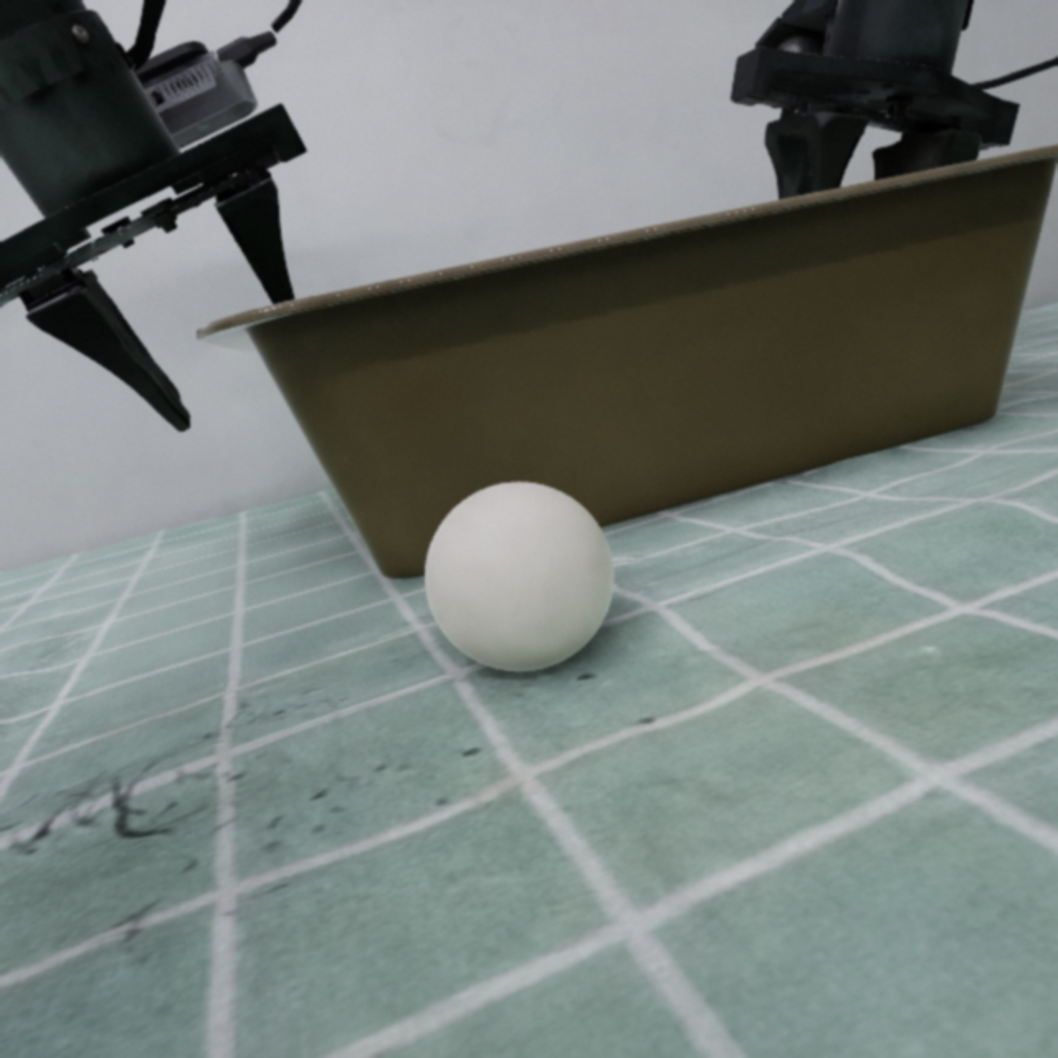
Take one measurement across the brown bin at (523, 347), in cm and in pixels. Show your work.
Physical size: about 25.0 cm
Endpoints: (311, 447), (1024, 299)
Size in pixels = sqrt((1024 - 311)^2 + (447 - 299)^2) = 728 px
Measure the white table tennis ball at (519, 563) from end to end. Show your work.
Physical size: about 3.8 cm
Endpoints: (519, 482), (519, 670)
Size in pixels = 670 - 482 = 188 px
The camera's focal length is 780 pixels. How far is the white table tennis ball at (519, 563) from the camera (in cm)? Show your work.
Distance from the camera = focal length * physical size / size in pixels = 780 * 3.8 / 188 = 15.8 cm
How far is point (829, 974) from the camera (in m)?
0.081
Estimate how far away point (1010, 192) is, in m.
0.258
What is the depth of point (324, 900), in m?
0.109
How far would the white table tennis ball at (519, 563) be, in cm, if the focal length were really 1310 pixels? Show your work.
Distance from the camera = focal length * physical size / size in pixels = 1310 * 3.8 / 188 = 26.5 cm
